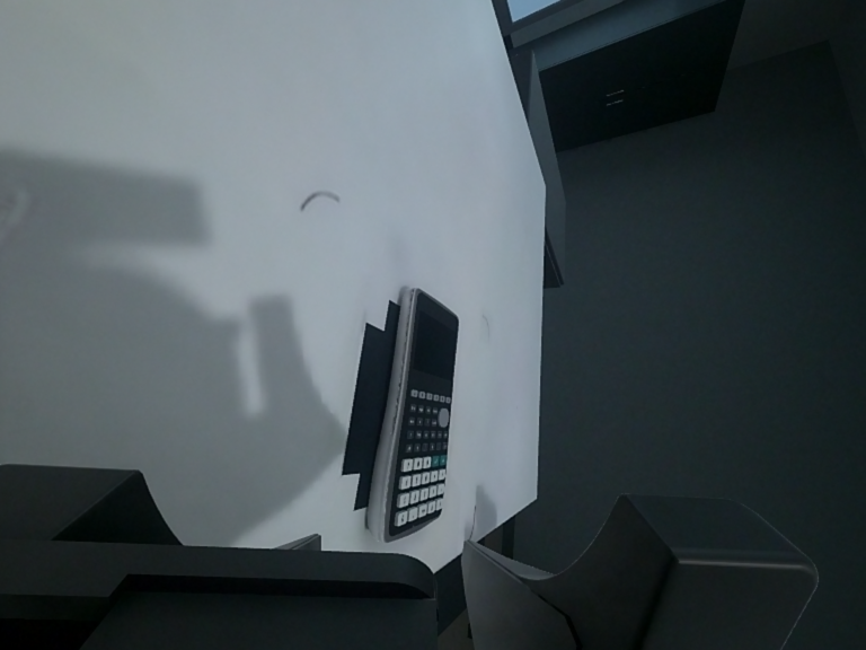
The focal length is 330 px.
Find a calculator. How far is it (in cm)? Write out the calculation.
Location: (424, 393)
Edges: (400, 538), (435, 298)
Size in pixels = √((435 − 400)² + (538 − 298)²) = 243 px
Physical size ≈ 18.4 cm
Distance = focal length × physical size / size in pixels = 330 × 18.4 / 243 = 25.0 cm
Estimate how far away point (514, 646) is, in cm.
8.0
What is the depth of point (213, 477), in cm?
14.7
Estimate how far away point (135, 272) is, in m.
0.125
